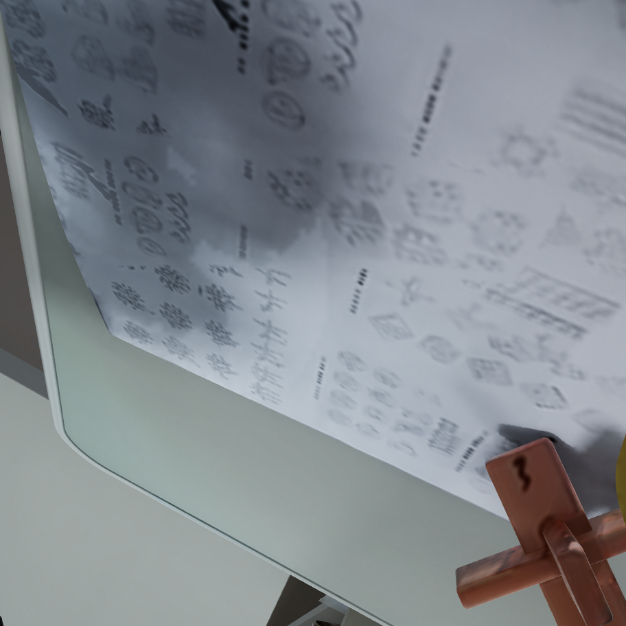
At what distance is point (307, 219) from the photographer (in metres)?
0.271

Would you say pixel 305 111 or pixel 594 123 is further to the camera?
pixel 305 111

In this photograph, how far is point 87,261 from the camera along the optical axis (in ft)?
1.197

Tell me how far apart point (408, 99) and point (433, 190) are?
3.3 cm

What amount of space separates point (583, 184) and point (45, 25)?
0.585 feet

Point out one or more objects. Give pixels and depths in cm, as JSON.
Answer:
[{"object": "wooden burr puzzle", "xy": [587, 578], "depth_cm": 26.2}]

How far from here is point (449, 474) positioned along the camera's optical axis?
0.370m

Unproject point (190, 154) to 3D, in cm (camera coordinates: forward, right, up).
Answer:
(27.1, -4.4, 5.6)

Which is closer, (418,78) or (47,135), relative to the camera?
(418,78)

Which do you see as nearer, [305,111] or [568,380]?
[305,111]

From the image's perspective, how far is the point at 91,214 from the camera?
13.02 inches

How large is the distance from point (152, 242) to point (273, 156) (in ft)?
0.310

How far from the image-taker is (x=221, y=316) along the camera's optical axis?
349 mm

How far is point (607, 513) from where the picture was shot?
0.312 m

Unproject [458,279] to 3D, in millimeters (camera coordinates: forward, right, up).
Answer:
(260, 49, 12)

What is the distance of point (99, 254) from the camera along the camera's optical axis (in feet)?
1.162

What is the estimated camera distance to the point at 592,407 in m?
0.282

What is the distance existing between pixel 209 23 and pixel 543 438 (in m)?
0.202
